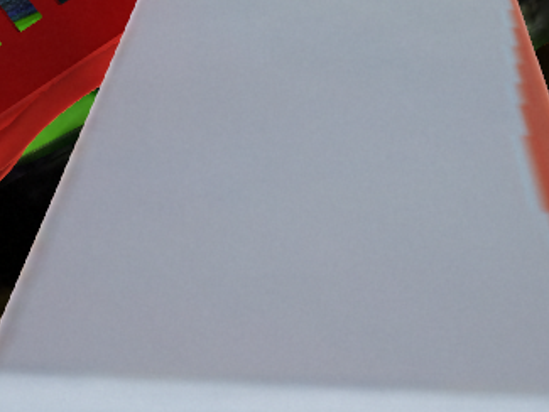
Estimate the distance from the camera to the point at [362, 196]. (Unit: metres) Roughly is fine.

0.08

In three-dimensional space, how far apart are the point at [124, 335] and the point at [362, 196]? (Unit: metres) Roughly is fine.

0.02

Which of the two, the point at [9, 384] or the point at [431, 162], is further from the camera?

point at [431, 162]

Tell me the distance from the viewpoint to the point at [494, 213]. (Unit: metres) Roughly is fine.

0.08

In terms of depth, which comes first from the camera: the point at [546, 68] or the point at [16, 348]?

point at [16, 348]

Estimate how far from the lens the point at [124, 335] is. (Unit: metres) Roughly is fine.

0.07

